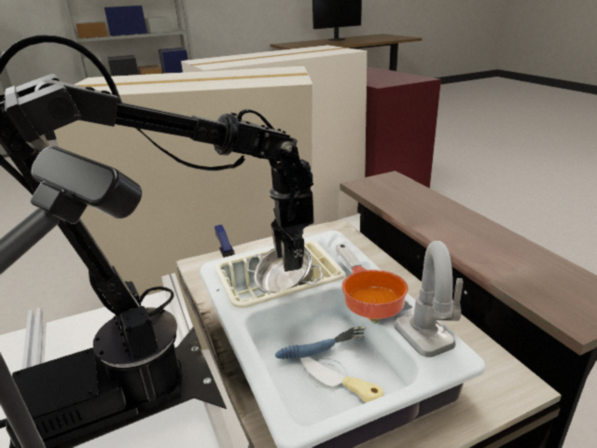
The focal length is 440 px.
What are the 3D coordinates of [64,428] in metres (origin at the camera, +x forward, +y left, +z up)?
(0.515, 0.272, -0.238)

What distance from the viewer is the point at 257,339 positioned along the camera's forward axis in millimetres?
654

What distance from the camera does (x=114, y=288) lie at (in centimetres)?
50.5

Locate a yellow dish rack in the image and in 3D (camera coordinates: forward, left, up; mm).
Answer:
(326, 262), at (745, -48, -65)

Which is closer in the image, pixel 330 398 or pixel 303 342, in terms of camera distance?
pixel 330 398

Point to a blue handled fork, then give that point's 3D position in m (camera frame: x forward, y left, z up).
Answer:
(345, 335), at (0.647, -0.069, -0.163)

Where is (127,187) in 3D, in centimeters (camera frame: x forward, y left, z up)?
(28.6, 11.1, 2.4)

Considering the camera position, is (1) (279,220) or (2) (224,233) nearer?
(1) (279,220)

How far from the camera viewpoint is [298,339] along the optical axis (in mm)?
666

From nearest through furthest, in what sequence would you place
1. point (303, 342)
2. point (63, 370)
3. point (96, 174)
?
point (96, 174), point (63, 370), point (303, 342)

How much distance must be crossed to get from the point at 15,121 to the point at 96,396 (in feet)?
1.066

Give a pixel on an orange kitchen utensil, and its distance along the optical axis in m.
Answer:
(360, 291), 0.667 m

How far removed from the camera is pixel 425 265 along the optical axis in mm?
546

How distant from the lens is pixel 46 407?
0.503 meters

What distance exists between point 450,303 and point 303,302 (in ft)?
0.831

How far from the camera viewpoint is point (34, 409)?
0.501 metres

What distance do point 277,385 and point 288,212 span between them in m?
0.230

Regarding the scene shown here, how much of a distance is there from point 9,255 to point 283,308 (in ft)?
1.425

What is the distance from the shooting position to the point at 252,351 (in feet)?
1.865

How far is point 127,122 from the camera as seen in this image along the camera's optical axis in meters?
0.446

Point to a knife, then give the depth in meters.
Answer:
(316,371), 0.604 meters
